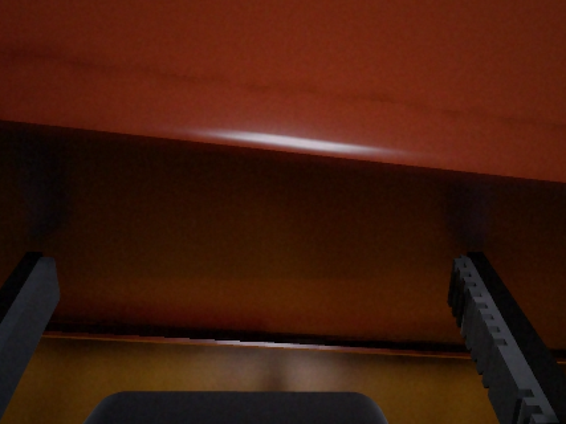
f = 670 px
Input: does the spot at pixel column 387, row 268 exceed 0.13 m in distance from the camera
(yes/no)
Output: yes
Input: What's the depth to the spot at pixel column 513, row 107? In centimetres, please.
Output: ~12.9 cm
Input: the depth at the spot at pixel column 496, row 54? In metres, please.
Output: ~0.132 m
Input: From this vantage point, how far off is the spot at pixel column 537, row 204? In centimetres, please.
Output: ~13.4 cm
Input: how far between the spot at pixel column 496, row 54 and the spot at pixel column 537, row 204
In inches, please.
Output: ~1.2 in
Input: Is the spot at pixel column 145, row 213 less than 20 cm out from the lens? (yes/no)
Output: yes
